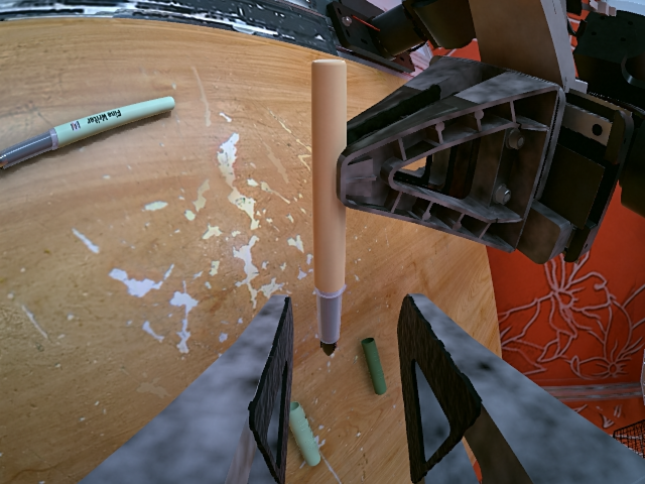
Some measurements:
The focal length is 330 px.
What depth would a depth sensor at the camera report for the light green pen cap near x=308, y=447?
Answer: 21.6 centimeters.
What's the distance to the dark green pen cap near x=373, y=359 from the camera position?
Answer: 28.7 centimeters.
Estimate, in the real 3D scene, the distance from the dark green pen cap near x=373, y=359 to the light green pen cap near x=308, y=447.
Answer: 10.1 centimeters.
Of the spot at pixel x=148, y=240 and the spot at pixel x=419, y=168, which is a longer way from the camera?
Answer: The spot at pixel x=148, y=240.
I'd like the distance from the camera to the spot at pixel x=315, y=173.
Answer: 9.6 centimeters.
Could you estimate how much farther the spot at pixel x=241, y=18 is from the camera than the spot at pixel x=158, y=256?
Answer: 7.2 centimeters.
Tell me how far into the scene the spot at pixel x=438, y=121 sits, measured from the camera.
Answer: 8.8 centimeters.
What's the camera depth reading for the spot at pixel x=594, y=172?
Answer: 8.6 centimeters.
